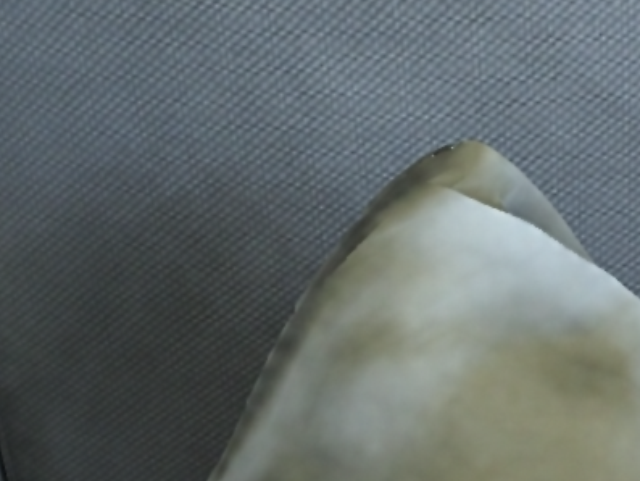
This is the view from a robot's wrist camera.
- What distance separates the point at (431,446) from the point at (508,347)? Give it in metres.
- 0.014 metres
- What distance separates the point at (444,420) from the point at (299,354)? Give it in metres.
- 0.017 metres
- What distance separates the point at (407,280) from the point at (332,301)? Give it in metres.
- 0.008 metres
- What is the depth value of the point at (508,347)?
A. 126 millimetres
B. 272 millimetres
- A
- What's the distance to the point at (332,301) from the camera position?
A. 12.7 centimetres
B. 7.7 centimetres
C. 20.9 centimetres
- A
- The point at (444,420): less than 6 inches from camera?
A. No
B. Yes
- B
